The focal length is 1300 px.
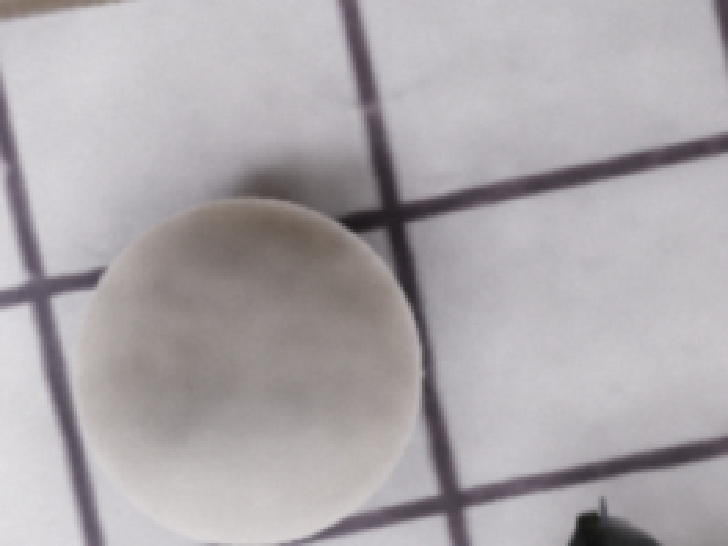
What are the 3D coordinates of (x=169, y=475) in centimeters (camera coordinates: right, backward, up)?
(-2.0, -13.4, -2.1)

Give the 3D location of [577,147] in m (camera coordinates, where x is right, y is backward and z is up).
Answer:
(0.028, -0.174, 0.016)

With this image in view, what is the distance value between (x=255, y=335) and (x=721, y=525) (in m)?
0.08

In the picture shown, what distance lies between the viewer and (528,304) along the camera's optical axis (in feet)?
0.57

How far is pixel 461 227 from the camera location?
0.17 metres

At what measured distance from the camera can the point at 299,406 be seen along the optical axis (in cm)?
13.1

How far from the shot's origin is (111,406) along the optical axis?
0.443 feet

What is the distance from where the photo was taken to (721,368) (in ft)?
0.58

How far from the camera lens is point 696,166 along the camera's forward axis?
0.575ft

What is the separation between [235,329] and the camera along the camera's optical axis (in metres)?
0.13

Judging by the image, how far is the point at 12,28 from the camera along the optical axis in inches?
6.60
